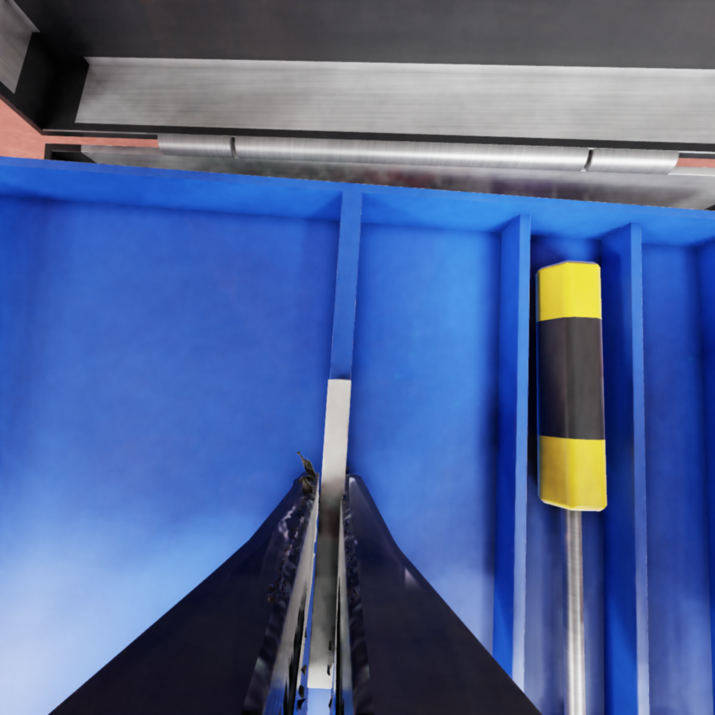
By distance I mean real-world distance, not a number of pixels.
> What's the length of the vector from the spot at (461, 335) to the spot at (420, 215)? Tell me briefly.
I get 3.5 centimetres.
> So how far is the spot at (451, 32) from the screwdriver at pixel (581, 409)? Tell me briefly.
It comes to 10.1 centimetres.
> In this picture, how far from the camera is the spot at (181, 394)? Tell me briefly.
10.3 centimetres, roughly.
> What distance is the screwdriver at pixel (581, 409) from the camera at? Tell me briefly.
Close to 9.1 centimetres.
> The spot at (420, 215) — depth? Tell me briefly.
10.3 centimetres from the camera.
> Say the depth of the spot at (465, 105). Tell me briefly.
About 10.5 centimetres.
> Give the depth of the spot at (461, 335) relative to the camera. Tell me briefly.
About 10.7 centimetres from the camera.
